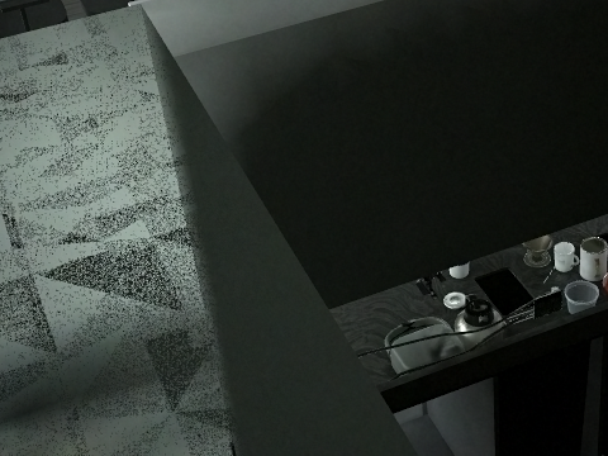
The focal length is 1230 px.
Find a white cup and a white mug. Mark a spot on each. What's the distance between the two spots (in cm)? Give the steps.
White cup: pixel (593, 257), depth: about 426.0 cm
White mug: pixel (565, 261), depth: about 434.3 cm
Difference in the image plane: about 8.6 cm
Depth difference = 434.3 - 426.0 = 8.3 cm
Distance = sqrt(difference in the image plane^2 + depth difference^2) = sqrt(8.6^2 + 8.3^2) = 12.0 cm
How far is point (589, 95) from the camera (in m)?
3.52
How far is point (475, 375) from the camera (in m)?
3.97
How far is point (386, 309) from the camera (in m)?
4.28
